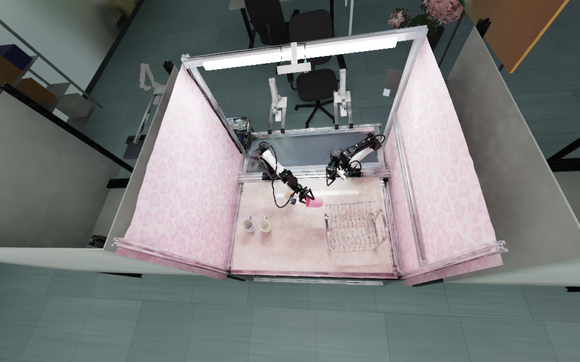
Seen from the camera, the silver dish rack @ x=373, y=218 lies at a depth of 1.55 meters.
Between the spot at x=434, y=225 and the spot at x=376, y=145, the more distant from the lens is the spot at x=376, y=145.
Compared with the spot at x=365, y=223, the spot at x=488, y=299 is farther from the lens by 0.30 meters.
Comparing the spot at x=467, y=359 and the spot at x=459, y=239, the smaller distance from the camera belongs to the spot at x=459, y=239.
